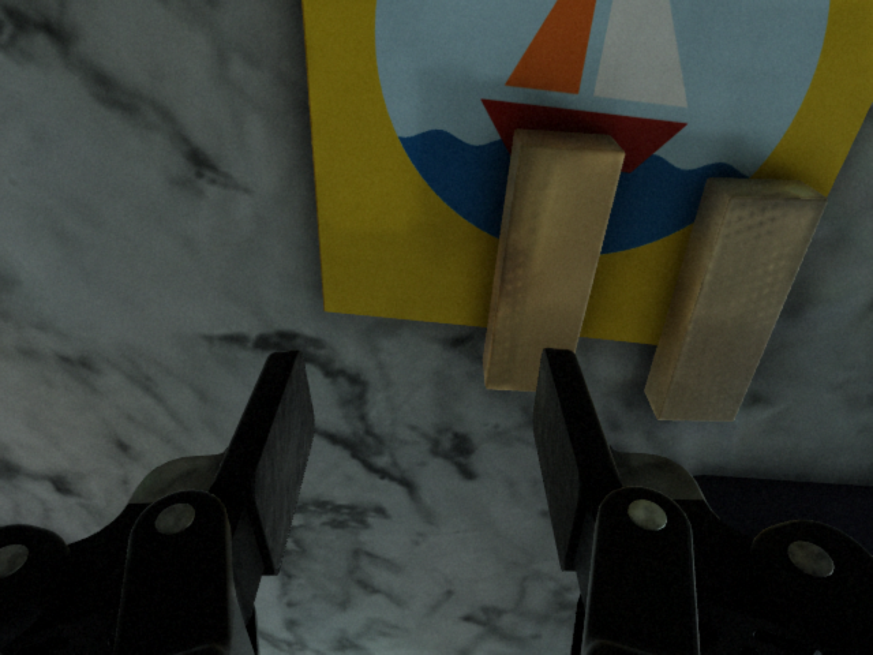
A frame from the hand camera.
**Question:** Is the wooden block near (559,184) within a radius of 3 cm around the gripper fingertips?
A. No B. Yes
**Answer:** A. No

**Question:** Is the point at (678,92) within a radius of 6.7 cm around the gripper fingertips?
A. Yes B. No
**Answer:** B. No

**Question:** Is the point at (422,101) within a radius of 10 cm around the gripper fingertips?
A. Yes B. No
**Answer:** A. Yes

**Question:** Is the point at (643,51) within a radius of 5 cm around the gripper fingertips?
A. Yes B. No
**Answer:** B. No

